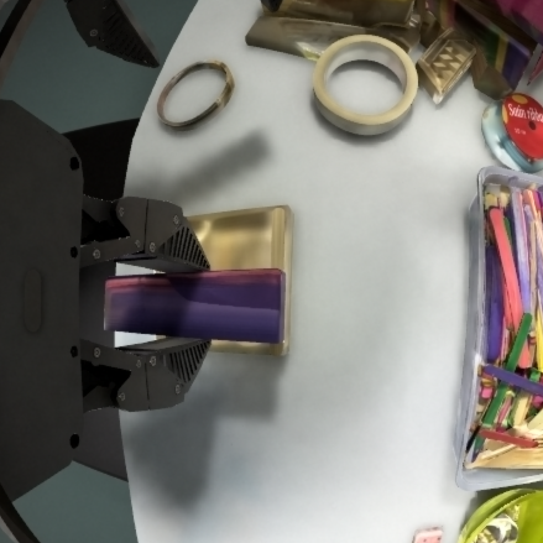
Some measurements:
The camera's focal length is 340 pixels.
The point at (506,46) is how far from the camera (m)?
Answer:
The depth is 0.22m.
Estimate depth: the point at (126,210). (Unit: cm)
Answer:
12cm or so.
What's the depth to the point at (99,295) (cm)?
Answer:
Roughly 46cm from the viewpoint.
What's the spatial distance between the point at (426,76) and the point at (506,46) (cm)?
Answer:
approx 10cm
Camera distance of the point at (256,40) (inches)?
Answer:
Around 12in.
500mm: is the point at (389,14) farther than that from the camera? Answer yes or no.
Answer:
no
